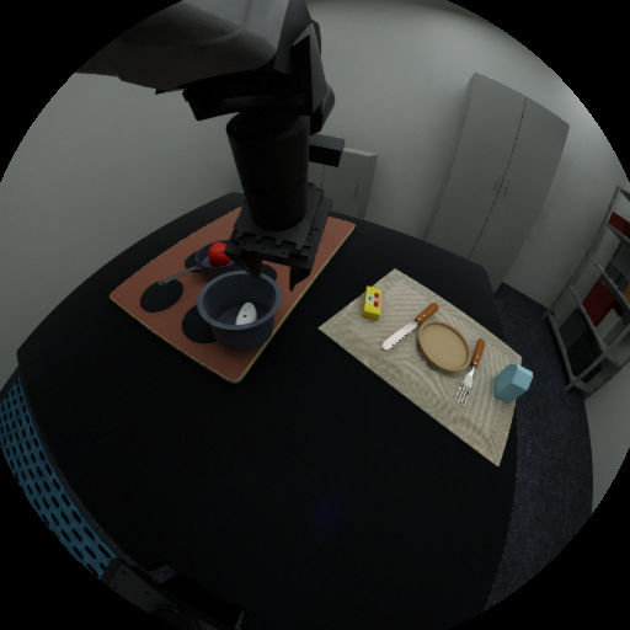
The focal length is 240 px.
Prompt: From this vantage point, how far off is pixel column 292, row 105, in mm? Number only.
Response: 90

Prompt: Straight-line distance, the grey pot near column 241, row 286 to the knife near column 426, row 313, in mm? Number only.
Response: 376

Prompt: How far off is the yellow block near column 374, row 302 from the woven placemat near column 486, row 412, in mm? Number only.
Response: 309

